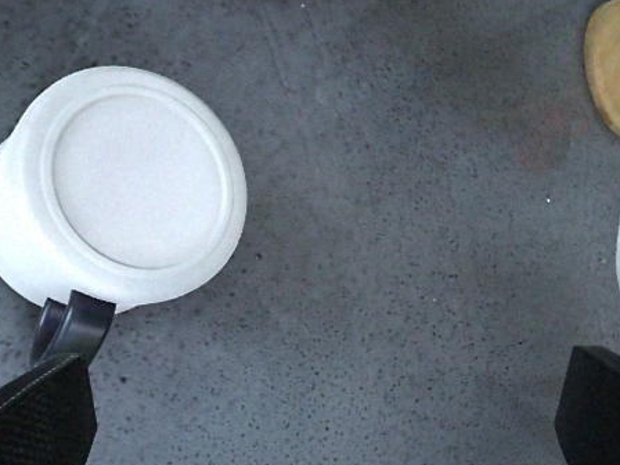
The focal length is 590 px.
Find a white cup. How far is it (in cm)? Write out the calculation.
Location: (112, 206)
Endpoints: (26, 109), (163, 300)
Size in pixels = √((163 − 26)² + (300 − 109)²) = 235 px
Actual size ≈ 7.7 cm
Distance = focal length × actual size / size in pixels = 590 × 7.7 / 235 = 19.3 cm
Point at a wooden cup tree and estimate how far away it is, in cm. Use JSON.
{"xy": [616, 51], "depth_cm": 55.0}
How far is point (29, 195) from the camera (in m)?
0.191
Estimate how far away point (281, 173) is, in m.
0.346
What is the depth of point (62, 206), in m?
0.198
